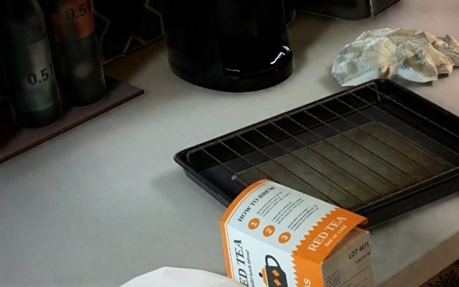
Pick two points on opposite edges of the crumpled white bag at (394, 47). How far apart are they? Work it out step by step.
Physical size ≈ 5.8 cm
Opposite edges: (393, 30), (396, 77)
Size in the image = √((396 − 393)² + (77 − 30)²) = 47 px
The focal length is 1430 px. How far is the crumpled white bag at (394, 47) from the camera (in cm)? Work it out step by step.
Depth = focal length × physical size ÷ size in the image = 1430 × 5.8 ÷ 47 = 176.5 cm
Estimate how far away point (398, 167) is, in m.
1.55
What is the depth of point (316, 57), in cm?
183.9
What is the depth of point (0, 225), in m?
1.55
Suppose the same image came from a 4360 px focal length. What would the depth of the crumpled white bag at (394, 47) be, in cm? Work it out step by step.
Depth = focal length × physical size ÷ size in the image = 4360 × 5.8 ÷ 47 = 538.0 cm
